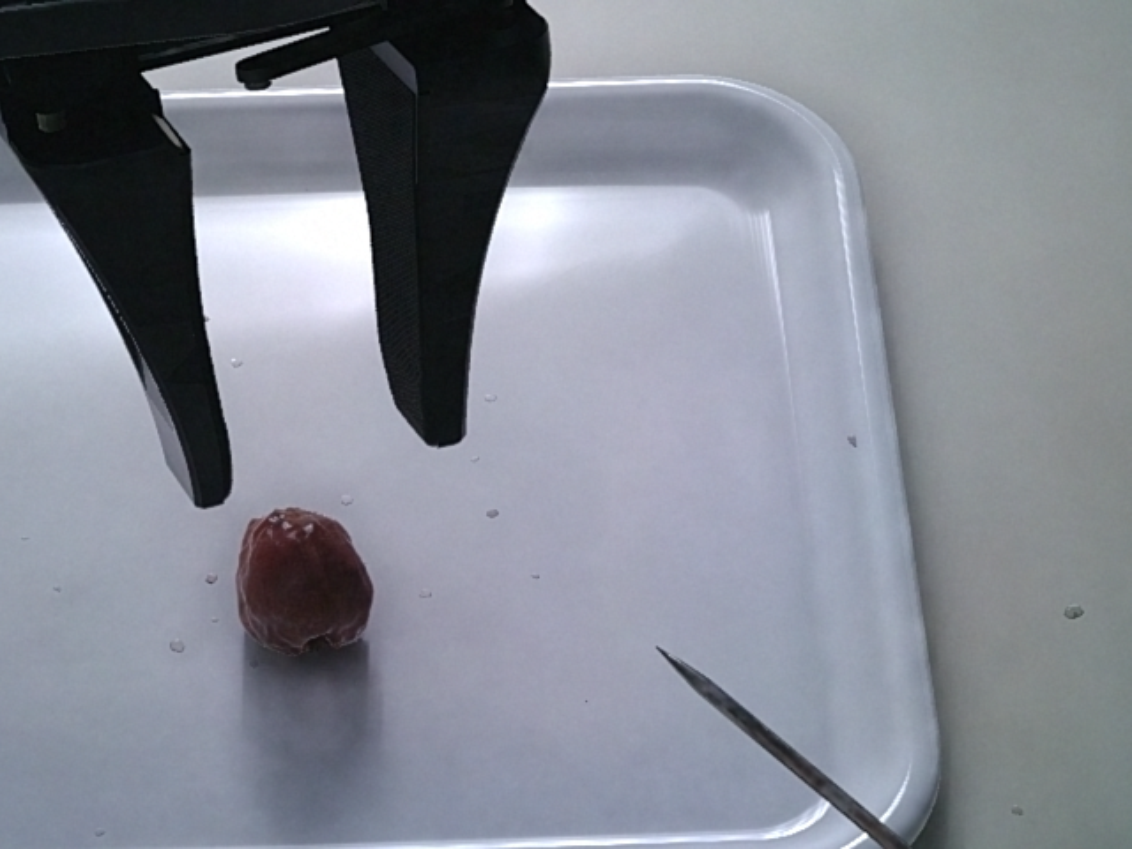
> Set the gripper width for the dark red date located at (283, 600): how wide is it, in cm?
2.3 centimetres
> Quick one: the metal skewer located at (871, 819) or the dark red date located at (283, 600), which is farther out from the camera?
the dark red date
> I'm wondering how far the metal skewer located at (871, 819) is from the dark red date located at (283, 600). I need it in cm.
17.4 centimetres
